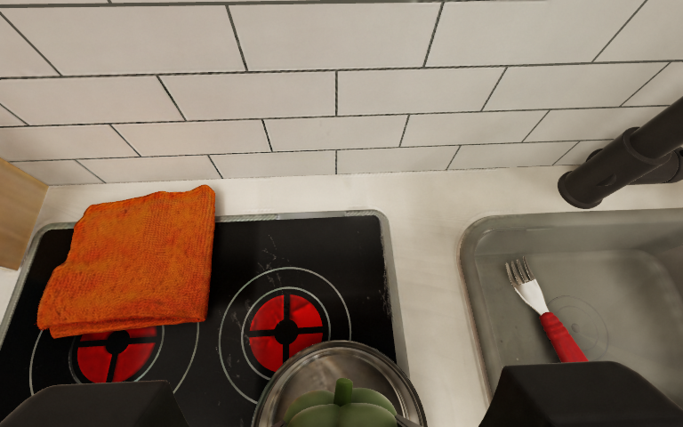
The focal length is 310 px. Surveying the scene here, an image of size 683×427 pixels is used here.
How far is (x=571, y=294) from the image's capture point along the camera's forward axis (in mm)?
298

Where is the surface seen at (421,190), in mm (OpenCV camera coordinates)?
(70, -20, 269)

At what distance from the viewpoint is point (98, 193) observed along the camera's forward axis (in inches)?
10.27

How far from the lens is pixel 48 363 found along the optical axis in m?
0.204

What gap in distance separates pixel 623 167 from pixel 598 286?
14.4 centimetres

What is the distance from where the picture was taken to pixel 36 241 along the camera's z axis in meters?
0.238

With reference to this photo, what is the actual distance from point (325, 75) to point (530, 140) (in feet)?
0.572

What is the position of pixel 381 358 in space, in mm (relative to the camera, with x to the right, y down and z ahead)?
(23, 86, 183)

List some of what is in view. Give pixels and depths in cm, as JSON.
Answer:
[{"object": "orange folded cloth", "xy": [131, 277], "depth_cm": 22.0}, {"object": "fork", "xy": [569, 352], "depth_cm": 26.4}]

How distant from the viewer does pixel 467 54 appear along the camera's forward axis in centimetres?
16.9

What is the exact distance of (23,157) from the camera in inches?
8.90

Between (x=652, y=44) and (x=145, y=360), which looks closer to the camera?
(x=652, y=44)

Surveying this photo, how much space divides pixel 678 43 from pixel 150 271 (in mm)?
355

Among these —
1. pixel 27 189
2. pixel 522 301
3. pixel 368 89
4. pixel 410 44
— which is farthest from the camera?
pixel 522 301

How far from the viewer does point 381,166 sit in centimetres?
26.7

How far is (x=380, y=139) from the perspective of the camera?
0.232 meters

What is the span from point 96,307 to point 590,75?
0.350 meters

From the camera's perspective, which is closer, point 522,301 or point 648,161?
point 648,161
